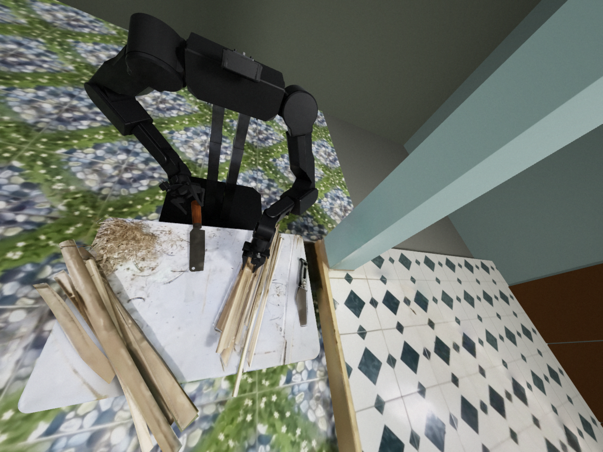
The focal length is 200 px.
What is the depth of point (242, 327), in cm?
67.7
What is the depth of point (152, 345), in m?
0.562
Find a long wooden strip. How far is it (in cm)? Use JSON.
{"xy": [246, 275], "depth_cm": 75.0}
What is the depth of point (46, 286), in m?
0.537
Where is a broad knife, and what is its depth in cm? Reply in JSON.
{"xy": [198, 249], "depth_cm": 75.2}
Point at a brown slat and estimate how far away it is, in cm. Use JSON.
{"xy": [115, 311], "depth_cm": 54.6}
